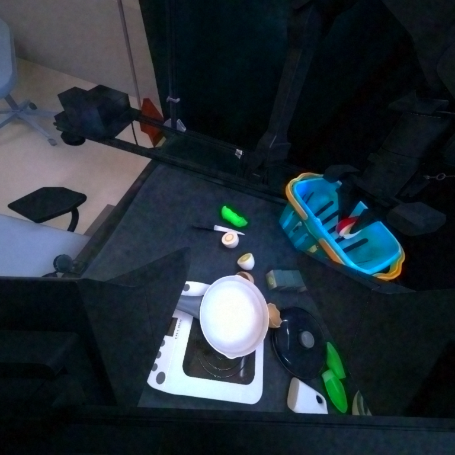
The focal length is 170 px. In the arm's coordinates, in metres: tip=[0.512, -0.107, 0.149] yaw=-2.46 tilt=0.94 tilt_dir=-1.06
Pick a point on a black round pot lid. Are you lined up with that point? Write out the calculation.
Black round pot lid: pixel (299, 358)
Spot straight below the gripper: (204, 304)
Error right in the picture ≈ 0.182 m
Error up in the picture ≈ -0.074 m
Picture right, in the arm's axes = (cos(yaw), sin(yaw)) = (cos(-2.46), sin(-2.46)) = (-0.777, -0.630)
Picture up, in the arm's axes = (-sin(yaw), cos(yaw)) = (0.630, -0.777)
Move = error right × picture right + error up × picture up = 0.182 × (-0.777, -0.630) + (-0.074) × (0.630, -0.777) = (-0.188, -0.057) m
Goal = tip + move = (0.512, -0.107) + (-0.188, -0.057) = (0.324, -0.164) m
Length of the move = √((-0.188)² + (-0.057)²) = 0.196 m
Lined up (within 0.02 m)? 0.196 ≥ 0.02, so no
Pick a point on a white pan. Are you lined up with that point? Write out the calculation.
White pan: pixel (235, 326)
Spot straight below the gripper: (204, 304)
Error right in the picture ≈ 0.056 m
Error up in the picture ≈ -0.029 m
Picture right, in the arm's axes = (cos(yaw), sin(yaw)) = (cos(-2.46), sin(-2.46)) = (-0.777, -0.630)
Picture up, in the arm's axes = (-sin(yaw), cos(yaw)) = (0.630, -0.777)
Move = error right × picture right + error up × picture up = 0.056 × (-0.777, -0.630) + (-0.029) × (0.630, -0.777) = (-0.062, -0.013) m
Goal = tip + move = (0.512, -0.107) + (-0.062, -0.013) = (0.450, -0.120) m
Length of the move = √((-0.062)² + (-0.013)²) = 0.063 m
Lined up (within 0.02 m)? 0.063 ≥ 0.02, so no
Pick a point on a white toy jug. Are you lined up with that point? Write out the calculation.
White toy jug: pixel (298, 396)
Spot straight below the gripper: (204, 304)
Error right in the picture ≈ 0.162 m
Error up in the picture ≈ -0.121 m
Picture right, in the arm's axes = (cos(yaw), sin(yaw)) = (cos(-2.46), sin(-2.46)) = (-0.777, -0.630)
Picture up, in the arm's axes = (-sin(yaw), cos(yaw)) = (0.630, -0.777)
Move = error right × picture right + error up × picture up = 0.162 × (-0.777, -0.630) + (-0.121) × (0.630, -0.777) = (-0.202, -0.008) m
Goal = tip + move = (0.512, -0.107) + (-0.202, -0.008) = (0.310, -0.115) m
Length of the move = √((-0.202)² + (-0.008)²) = 0.202 m
Lined up (within 0.02 m)? 0.202 ≥ 0.02, so no
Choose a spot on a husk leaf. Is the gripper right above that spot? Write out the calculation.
Husk leaf: pixel (339, 373)
Spot straight below the gripper: (204, 304)
Error right in the picture ≈ 0.265 m
Error up in the picture ≈ -0.096 m
Picture right, in the arm's axes = (cos(yaw), sin(yaw)) = (cos(-2.46), sin(-2.46)) = (-0.777, -0.630)
Picture up, in the arm's axes = (-sin(yaw), cos(yaw)) = (0.630, -0.777)
Move = error right × picture right + error up × picture up = 0.265 × (-0.777, -0.630) + (-0.096) × (0.630, -0.777) = (-0.266, -0.092) m
Goal = tip + move = (0.512, -0.107) + (-0.266, -0.092) = (0.246, -0.199) m
Length of the move = √((-0.266)² + (-0.092)²) = 0.281 m
Lined up (within 0.02 m)? 0.281 ≥ 0.02, so no
